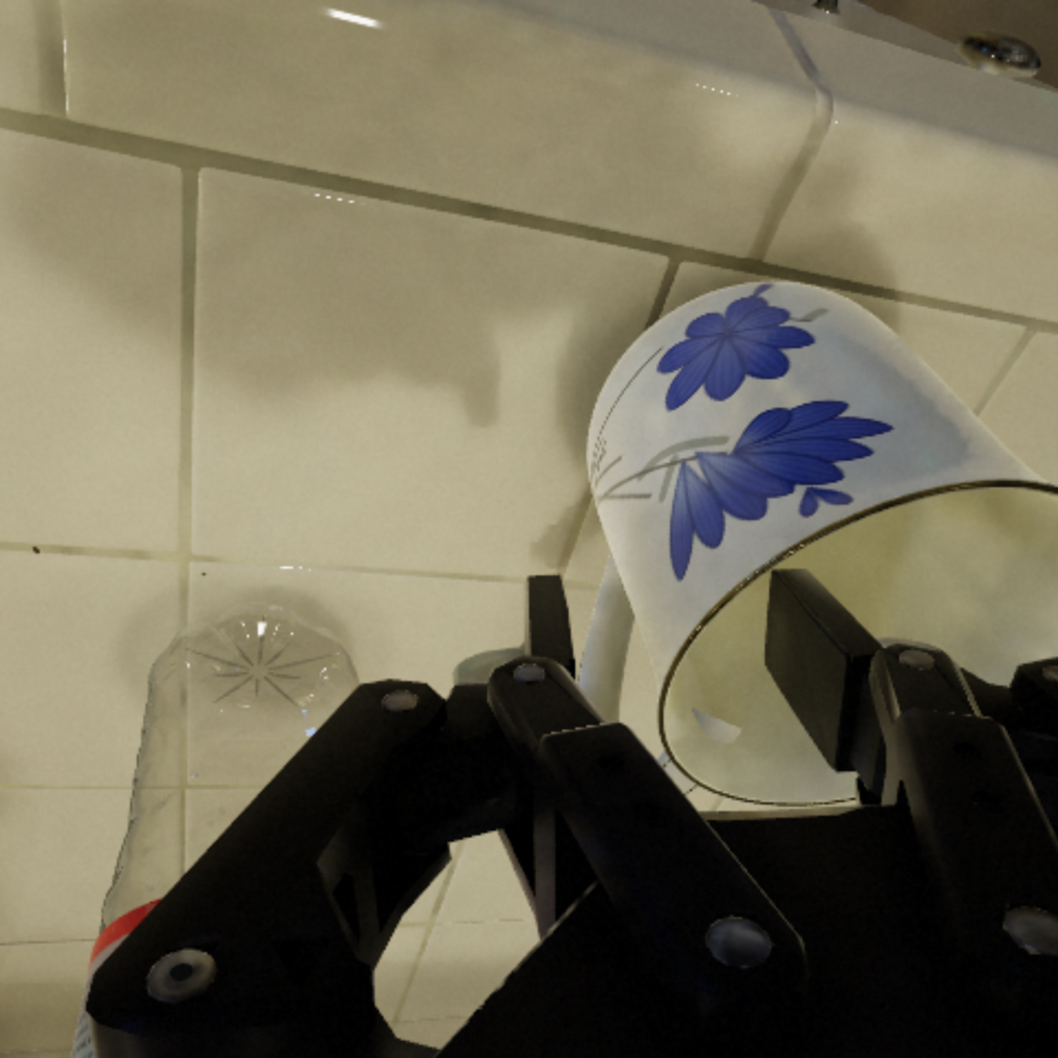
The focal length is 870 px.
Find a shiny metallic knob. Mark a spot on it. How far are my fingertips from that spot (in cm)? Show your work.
Where the fingertips would meet: pixel (662, 613), depth ≈ 17.4 cm
Shiny metallic knob: pixel (1015, 56), depth ≈ 31.3 cm
Ahead = object depth − fingertip depth = 31.3 − 17.4 = 13.9 cm
Right of the fingertips ≈ 14.8 cm
Down from the fingertips ≈ -18.6 cm
Distance = √(ahead² + right² + down²) = √(13.9² + 14.8² + (-18.6)²) = 27.5 cm
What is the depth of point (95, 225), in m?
0.185
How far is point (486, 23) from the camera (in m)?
0.172
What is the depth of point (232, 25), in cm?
16.4
